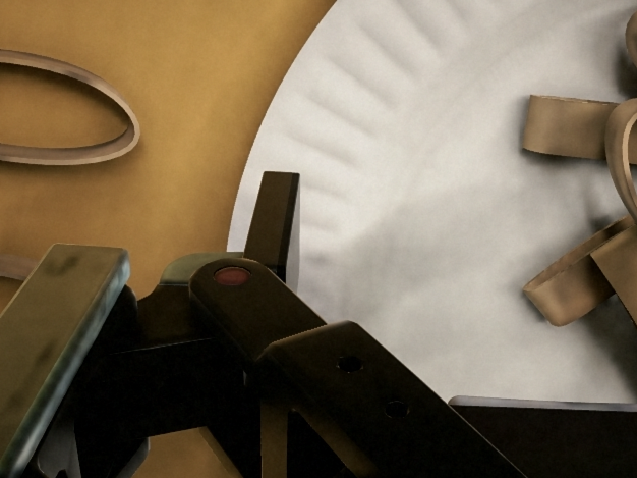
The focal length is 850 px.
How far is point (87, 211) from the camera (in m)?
0.21
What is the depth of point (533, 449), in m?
0.09
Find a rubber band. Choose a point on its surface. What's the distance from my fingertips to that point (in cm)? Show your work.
Where the fingertips would meet: pixel (485, 210), depth ≈ 17.1 cm
Rubber band: pixel (567, 128), depth ≈ 19.8 cm
Forward = object depth - fingertip depth = 19.8 - 17.1 = 2.7 cm
Right of the fingertips ≈ 2.2 cm
Down from the fingertips ≈ -2.2 cm
Straight-line distance = √(forward² + right² + down²) = √(2.7² + 2.2² + (-2.2)²) = 4.1 cm
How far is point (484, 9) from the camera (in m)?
0.19
